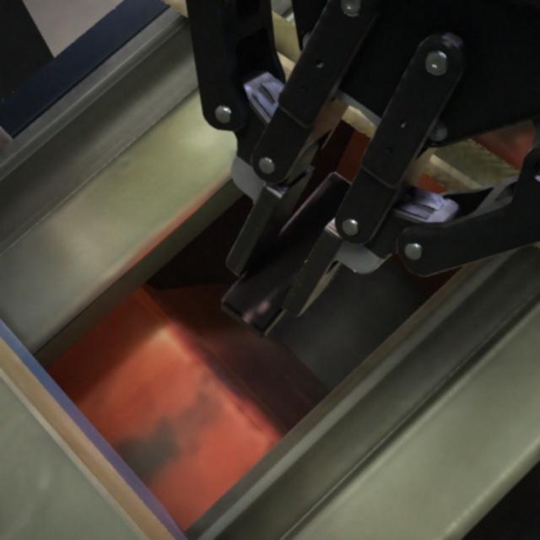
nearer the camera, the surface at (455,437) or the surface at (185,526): The surface at (455,437)
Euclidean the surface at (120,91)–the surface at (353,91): 21.1 cm
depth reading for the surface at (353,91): 25.4 cm
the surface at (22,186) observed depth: 43.5 cm
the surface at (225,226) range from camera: 56.3 cm
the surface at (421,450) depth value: 40.4 cm
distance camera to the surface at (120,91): 44.3 cm
